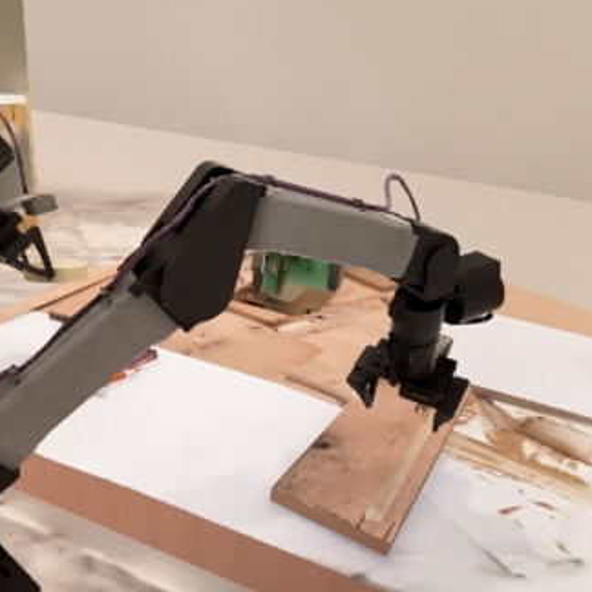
Verify: the point at <492, 360> has smaller depth from the camera than the long wooden strip at <379, 499>. (yes/no)
Answer:
no
closest to cam between the point at <382, 238> and the point at <123, 320>?
Answer:
the point at <123, 320>
How far apart, point to point, are the point at <123, 320> and the long wooden strip at <379, 499>?
Answer:
around 39.2 cm
Need depth of the point at <452, 249> from the camera.
Answer:
around 57.0 cm
